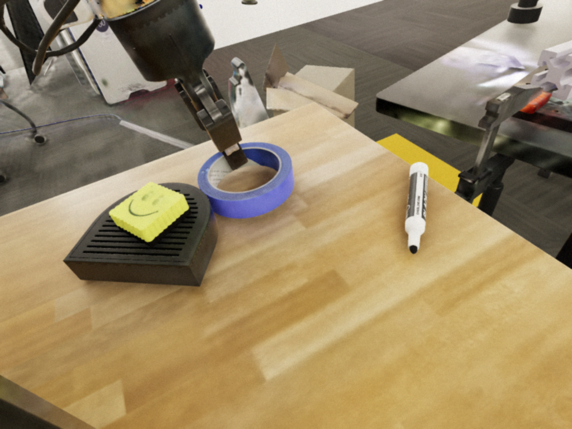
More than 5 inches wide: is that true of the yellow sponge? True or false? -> False
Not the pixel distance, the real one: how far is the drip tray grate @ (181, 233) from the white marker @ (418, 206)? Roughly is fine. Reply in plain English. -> Measured point to point, the drip tray grate @ (181, 233) and the white marker @ (418, 206) are 8 inches apart.
